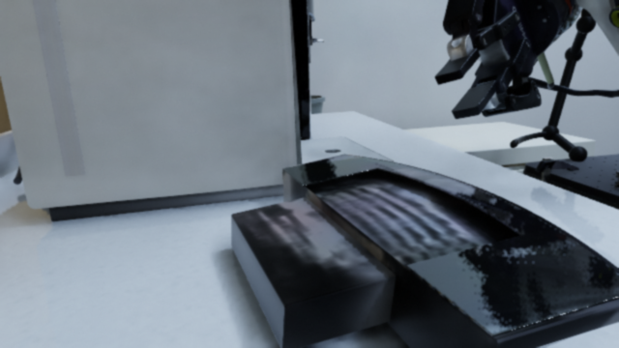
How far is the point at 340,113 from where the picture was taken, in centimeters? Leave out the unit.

110.2

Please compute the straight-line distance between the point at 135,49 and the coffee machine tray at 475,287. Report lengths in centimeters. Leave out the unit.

33.5

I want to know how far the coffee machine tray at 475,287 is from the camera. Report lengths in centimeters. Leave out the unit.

18.0

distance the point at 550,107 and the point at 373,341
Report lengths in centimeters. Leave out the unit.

178.6

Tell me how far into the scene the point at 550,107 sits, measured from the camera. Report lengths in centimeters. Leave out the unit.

173.8

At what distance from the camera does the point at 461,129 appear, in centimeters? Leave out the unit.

158.9

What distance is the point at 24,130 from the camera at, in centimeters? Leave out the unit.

38.7

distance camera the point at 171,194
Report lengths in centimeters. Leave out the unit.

42.6

